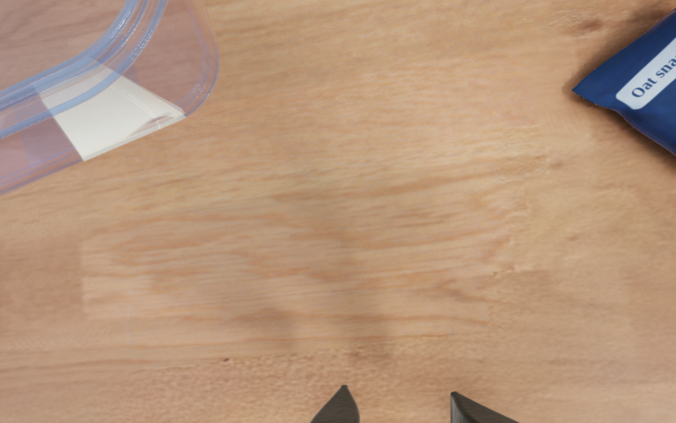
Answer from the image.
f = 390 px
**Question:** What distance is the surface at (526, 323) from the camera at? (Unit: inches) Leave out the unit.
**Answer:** 6.7

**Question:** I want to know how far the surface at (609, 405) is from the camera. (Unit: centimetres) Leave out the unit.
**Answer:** 16.2

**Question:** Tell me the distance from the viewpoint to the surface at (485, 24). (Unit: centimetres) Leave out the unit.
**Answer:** 18.3

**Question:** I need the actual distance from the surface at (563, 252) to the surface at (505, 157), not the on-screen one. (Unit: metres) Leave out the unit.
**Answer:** 0.048

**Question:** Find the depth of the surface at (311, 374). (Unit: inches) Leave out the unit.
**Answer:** 7.1

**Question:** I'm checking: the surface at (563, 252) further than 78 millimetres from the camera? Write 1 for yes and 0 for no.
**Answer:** 1

